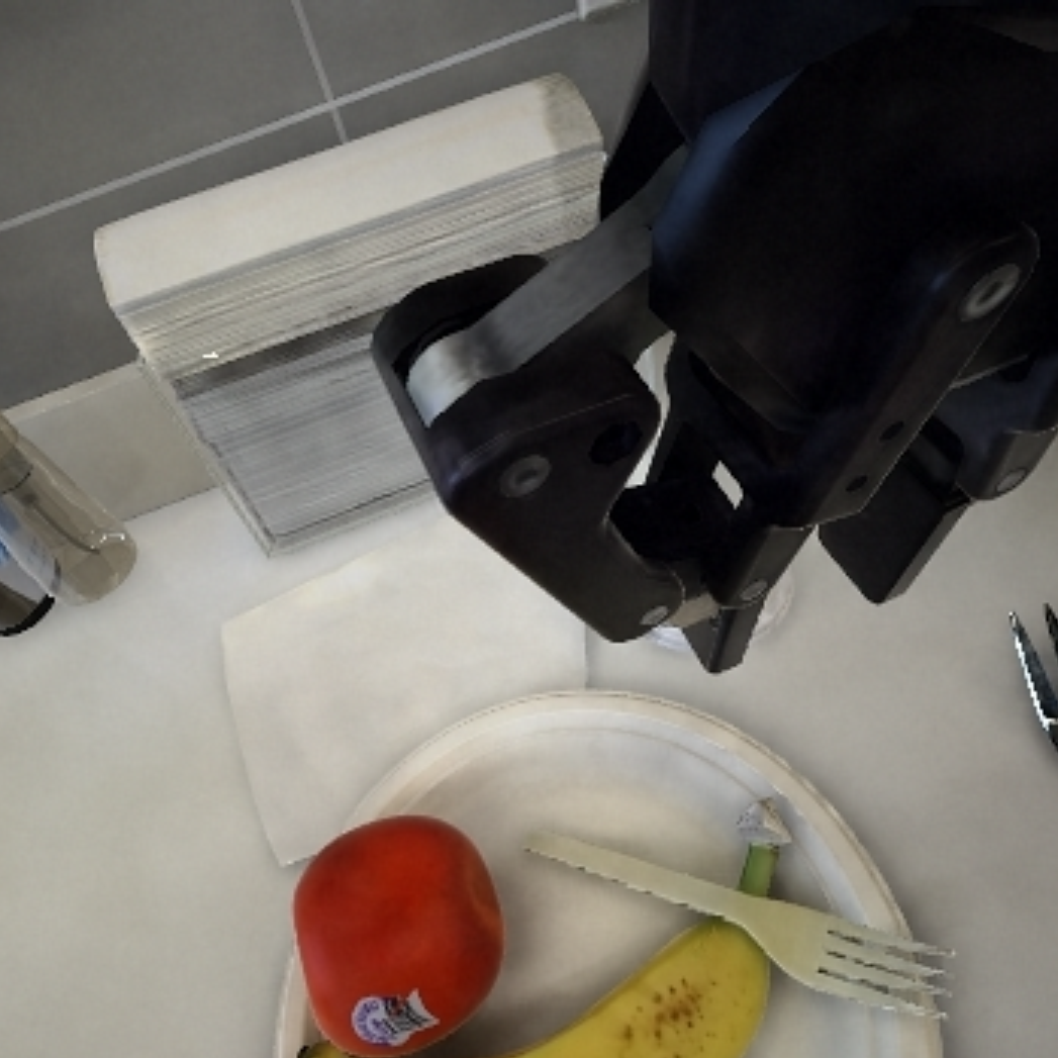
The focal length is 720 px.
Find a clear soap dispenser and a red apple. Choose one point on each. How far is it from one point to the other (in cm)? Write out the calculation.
Clear soap dispenser: at (28, 486), depth ≈ 42.8 cm
Red apple: at (359, 904), depth ≈ 23.6 cm
Difference across the image ≈ 27.4 cm
Depth difference = 42.8 - 23.6 = 19.2 cm
Total distance = sqrt(difference across the image^2 + depth difference^2) = sqrt(27.4^2 + 19.2^2) = 33.5 cm
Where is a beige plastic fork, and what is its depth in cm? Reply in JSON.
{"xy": [804, 935], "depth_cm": 24.8}
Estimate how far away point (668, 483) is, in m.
0.12
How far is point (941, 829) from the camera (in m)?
0.28
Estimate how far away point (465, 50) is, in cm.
41.1
